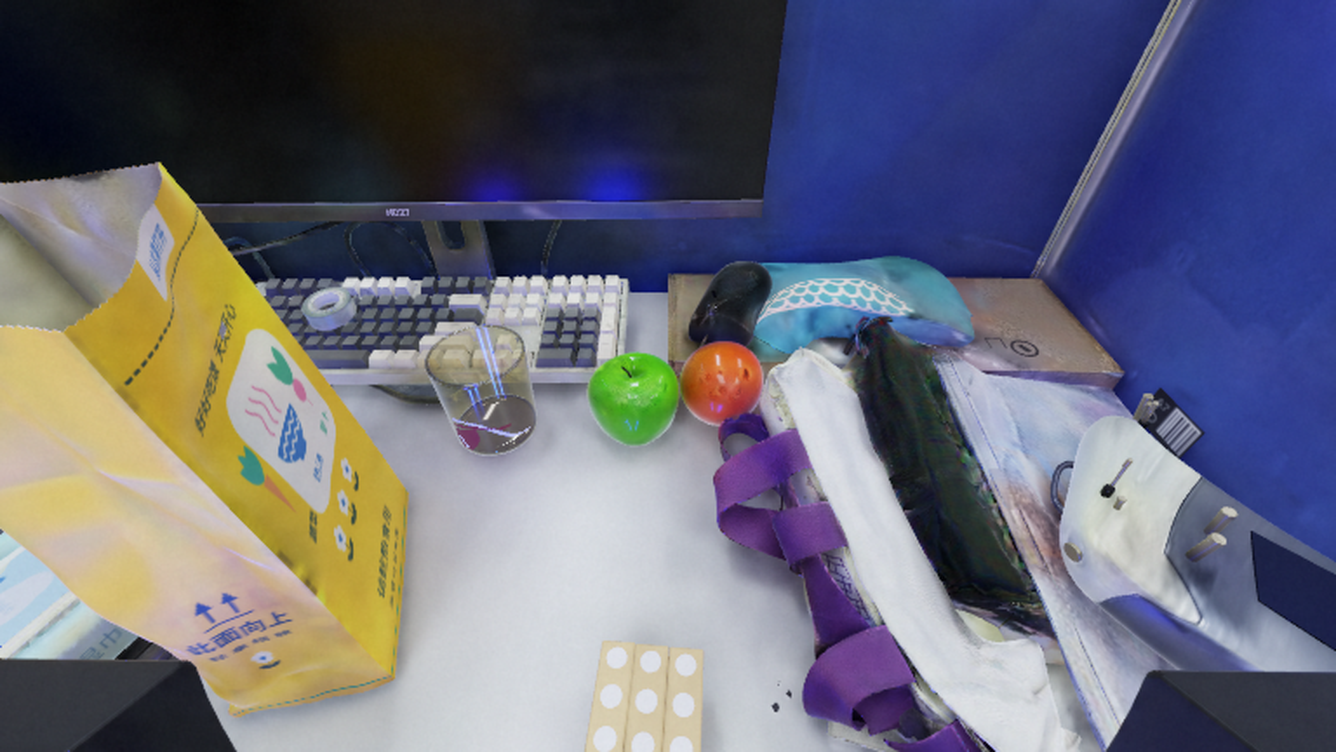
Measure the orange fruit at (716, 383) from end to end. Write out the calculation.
Physical size ≈ 7.4 cm
Edge pixels: (683, 400), (760, 362)
Apparent size = √((760 − 683)² + (400 − 362)²) = 86 px
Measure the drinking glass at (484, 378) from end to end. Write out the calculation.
Physical size ≈ 11.5 cm
Edge pixels: (463, 329), (516, 448)
Apparent size = √((516 − 463)² + (448 − 329)²) = 130 px
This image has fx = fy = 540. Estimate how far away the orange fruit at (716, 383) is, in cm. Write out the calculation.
Depth = focal length × physical size / apparent size = 540 × 7.4 / 86 = 46.5 cm
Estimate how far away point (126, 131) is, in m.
0.402
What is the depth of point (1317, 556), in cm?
30.6
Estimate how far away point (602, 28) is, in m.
0.364
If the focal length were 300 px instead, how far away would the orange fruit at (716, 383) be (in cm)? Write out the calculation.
Depth = focal length × physical size / apparent size = 300 × 7.4 / 86 = 25.8 cm
